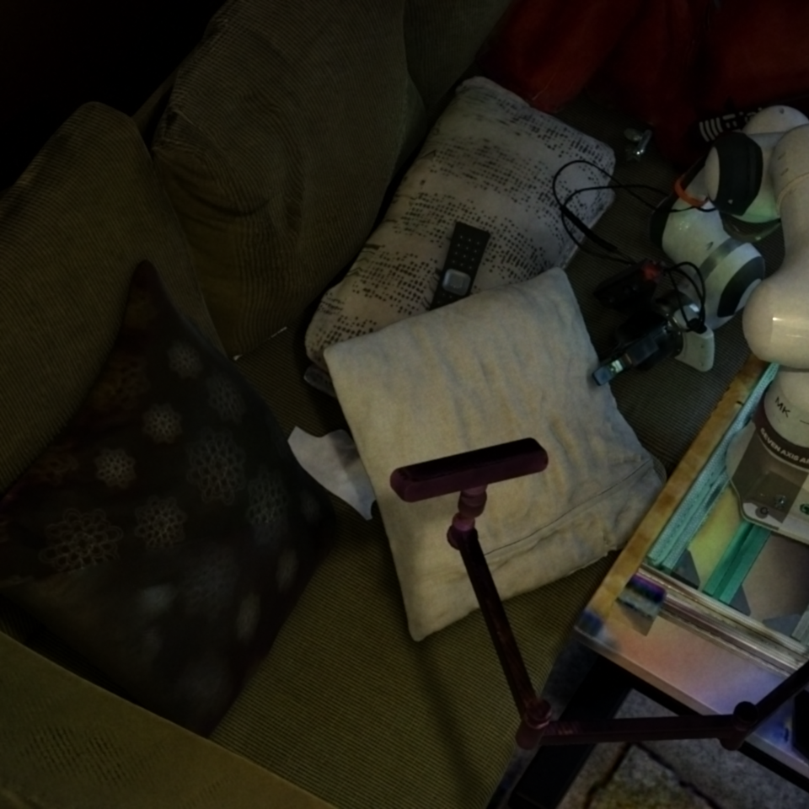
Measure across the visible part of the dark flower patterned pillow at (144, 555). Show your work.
Actual size ≈ 42.9 cm
Edge pixels: (84, 656), (250, 382)
Apparent size = √((250 - 84)² + (656 - 382)²) = 320 px
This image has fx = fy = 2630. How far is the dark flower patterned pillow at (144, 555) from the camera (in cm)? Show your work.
Depth = focal length × actual size / apparent size = 2630 × 42.9 / 320 = 352.6 cm
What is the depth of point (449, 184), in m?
3.756
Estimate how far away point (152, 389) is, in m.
3.307
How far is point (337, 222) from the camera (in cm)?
365.8
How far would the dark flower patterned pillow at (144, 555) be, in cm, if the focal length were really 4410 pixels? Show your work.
Depth = focal length × actual size / apparent size = 4410 × 42.9 / 320 = 591.2 cm
